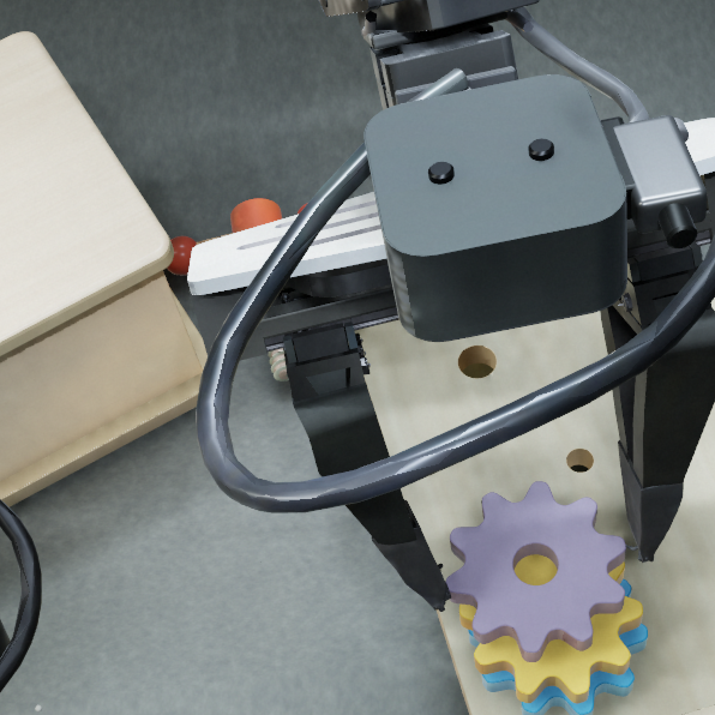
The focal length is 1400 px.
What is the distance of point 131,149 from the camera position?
72.4cm

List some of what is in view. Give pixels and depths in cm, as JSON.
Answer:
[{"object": "blue toy gear", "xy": [626, 682], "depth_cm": 41.3}]

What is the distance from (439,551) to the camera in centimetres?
45.1

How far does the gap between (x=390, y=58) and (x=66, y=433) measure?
0.329m

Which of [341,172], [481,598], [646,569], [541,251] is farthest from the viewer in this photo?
[646,569]

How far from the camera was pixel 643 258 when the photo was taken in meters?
0.364

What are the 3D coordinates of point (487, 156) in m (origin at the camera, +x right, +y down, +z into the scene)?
(0.026, -0.040, 0.279)

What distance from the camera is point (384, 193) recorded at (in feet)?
0.906

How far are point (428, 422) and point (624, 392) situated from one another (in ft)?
0.299

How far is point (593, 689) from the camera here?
0.413 metres

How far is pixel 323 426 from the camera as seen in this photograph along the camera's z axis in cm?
36.2

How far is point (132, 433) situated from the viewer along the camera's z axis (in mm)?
627

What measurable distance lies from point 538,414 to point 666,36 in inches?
20.91

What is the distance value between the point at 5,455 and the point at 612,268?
0.394 m

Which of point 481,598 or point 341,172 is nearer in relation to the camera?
point 341,172

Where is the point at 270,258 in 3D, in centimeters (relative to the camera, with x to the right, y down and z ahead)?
(-1.8, -2.0, 28.4)

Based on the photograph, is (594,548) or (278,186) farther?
(278,186)

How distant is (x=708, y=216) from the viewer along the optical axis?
363mm
